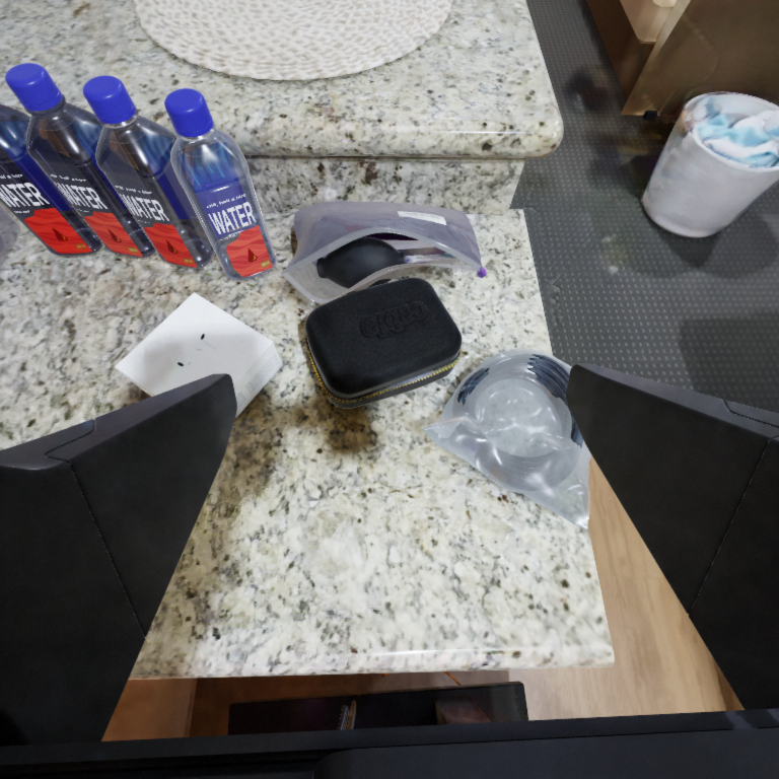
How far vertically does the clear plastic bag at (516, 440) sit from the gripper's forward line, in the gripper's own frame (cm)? 15.4 centimeters down.
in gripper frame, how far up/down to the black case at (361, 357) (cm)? 9.0 centimeters down.
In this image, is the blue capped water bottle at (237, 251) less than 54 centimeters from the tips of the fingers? Yes.
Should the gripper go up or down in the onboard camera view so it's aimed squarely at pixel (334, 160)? Up.
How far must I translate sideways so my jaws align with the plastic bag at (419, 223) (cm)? 3.7 centimeters right.
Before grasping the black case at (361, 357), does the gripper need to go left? Yes.
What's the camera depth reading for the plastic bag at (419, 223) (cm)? About 40.3 centimeters.
